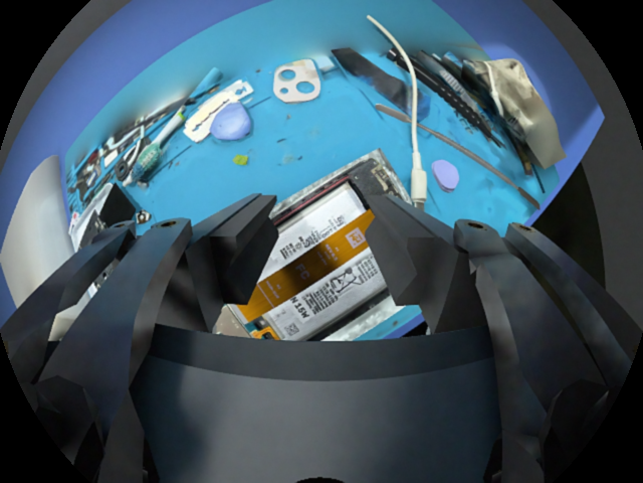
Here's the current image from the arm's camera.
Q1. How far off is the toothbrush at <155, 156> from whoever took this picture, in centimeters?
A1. About 12.0 cm

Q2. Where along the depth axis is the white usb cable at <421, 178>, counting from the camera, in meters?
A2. About 0.129 m

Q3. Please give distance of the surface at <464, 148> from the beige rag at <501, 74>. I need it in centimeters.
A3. About 8.1 cm

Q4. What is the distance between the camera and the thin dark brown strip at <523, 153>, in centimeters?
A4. About 13.1 cm

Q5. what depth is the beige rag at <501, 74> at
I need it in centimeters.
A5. About 10.7 cm

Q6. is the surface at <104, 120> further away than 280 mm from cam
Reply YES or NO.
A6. NO

